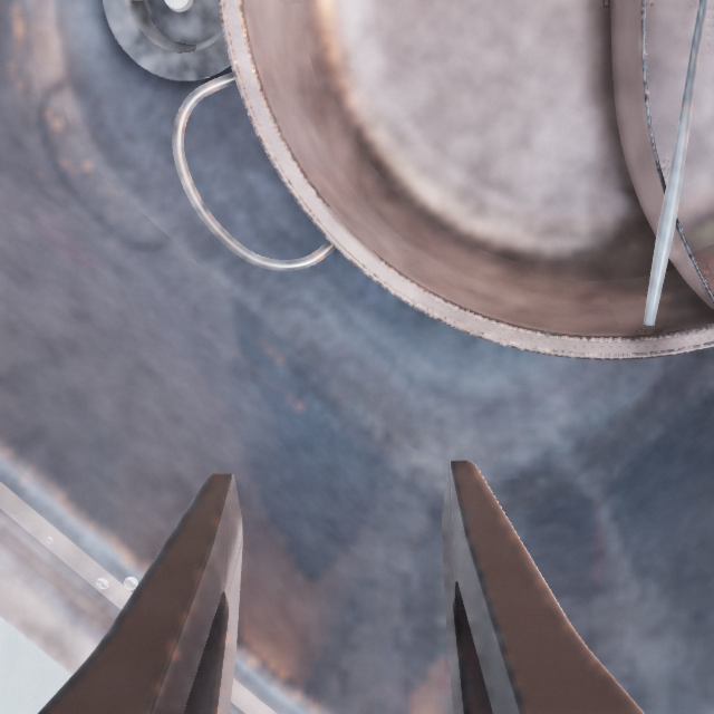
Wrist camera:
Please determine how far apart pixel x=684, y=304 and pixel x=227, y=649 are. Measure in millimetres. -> 289
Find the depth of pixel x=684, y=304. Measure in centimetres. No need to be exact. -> 34
